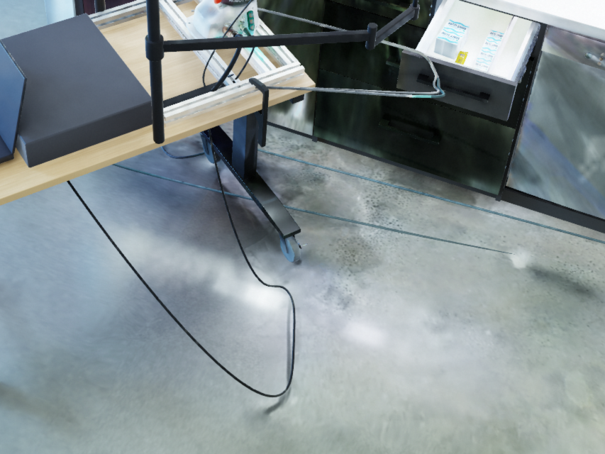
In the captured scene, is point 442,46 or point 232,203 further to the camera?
point 232,203

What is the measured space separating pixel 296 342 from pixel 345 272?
1.132 feet

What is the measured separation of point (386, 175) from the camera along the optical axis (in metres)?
4.29

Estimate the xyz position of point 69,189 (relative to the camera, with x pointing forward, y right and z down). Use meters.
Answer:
(4.152, -0.827, -0.135)

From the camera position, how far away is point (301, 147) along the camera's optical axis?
14.305ft

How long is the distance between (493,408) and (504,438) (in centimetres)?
10.6

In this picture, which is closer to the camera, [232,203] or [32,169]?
[32,169]

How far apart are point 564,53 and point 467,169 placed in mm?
654

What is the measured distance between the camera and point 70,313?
3783 millimetres

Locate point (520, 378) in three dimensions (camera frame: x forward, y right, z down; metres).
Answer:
(3.713, 0.693, 0.481)

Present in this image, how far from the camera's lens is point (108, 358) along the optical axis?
367.3 cm

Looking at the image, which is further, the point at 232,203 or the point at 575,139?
the point at 232,203

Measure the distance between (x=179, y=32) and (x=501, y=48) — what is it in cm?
99.6

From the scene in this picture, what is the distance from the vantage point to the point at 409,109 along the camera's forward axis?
4067 millimetres

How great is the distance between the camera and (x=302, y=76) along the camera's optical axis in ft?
11.39

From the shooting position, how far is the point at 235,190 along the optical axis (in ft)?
13.76

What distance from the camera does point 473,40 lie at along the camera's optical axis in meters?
3.71
